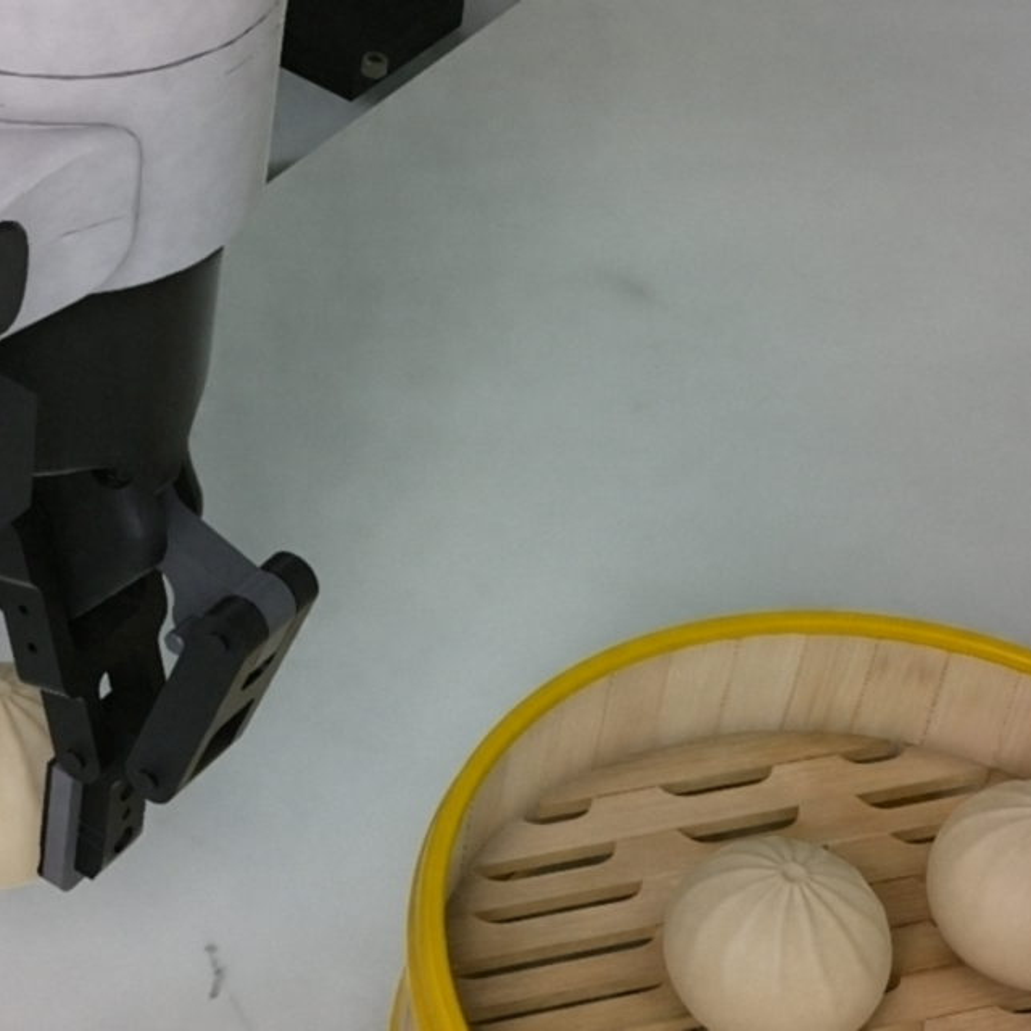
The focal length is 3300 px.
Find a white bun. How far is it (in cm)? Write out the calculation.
Position in the image: (791, 902)
Edge pixels: (664, 933), (889, 933)
Size in pixels = 889 - 664 = 225 px
True size ≈ 5.0 cm
Distance from the camera = focal length · true size / size in pixels = 3300 · 5.0 / 225 = 73.3 cm
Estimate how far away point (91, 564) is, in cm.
63.6
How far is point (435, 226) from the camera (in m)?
1.013
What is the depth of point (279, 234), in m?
1.002
